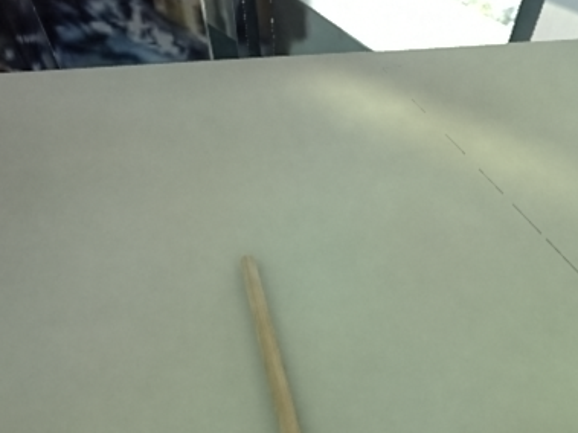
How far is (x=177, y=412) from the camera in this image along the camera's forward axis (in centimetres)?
18.2

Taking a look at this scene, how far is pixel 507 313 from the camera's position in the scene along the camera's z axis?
0.687ft

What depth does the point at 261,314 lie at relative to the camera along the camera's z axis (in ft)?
0.688

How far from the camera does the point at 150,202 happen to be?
0.294 m

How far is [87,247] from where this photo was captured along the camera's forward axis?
0.263 m

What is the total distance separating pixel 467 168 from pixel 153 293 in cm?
24.2

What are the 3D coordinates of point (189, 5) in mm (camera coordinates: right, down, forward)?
(-227, -515, 1173)

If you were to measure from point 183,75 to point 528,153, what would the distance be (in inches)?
12.84

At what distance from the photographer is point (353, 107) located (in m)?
0.391

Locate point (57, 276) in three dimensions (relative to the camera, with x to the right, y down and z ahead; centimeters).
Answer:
(-12.1, 3.5, 24.7)

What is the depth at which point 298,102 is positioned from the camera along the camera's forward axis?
398mm

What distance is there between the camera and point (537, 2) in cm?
91.4

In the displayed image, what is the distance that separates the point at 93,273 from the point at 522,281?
0.805 feet

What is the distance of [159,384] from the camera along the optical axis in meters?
0.193

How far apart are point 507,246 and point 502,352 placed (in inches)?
3.29

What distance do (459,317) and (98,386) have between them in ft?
0.586

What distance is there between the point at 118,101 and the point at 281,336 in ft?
0.919

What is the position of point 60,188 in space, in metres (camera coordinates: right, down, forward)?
(-0.144, -0.014, 0.307)
